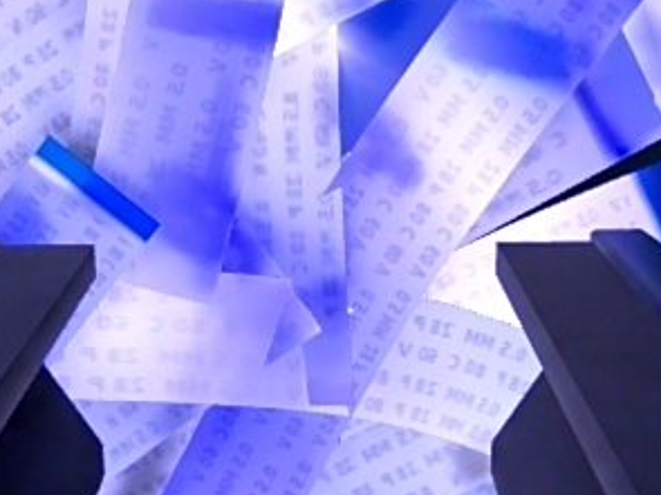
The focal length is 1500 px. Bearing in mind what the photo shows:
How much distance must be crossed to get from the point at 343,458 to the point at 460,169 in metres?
0.042

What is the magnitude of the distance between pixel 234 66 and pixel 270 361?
0.037 metres

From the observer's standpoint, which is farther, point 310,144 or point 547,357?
point 310,144

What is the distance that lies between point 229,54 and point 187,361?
0.127 ft

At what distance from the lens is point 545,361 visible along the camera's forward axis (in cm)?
9.1

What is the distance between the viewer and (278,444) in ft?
0.632

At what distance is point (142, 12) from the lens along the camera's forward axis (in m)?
0.177

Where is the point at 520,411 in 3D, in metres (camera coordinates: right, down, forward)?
(0.015, 0.013, 0.118)

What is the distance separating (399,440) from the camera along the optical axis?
194 millimetres

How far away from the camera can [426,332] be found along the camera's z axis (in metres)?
0.188

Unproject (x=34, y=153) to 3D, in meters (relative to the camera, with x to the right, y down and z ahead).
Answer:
(-0.035, -0.011, 0.176)

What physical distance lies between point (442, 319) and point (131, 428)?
4.2 centimetres

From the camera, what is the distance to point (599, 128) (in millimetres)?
181

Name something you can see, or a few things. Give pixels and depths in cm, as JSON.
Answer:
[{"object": "white flat cable", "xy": [86, 122], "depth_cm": 18.1}]

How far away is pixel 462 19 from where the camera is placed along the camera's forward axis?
0.576 ft

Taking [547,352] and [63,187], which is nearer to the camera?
[547,352]

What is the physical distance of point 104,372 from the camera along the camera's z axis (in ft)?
0.614
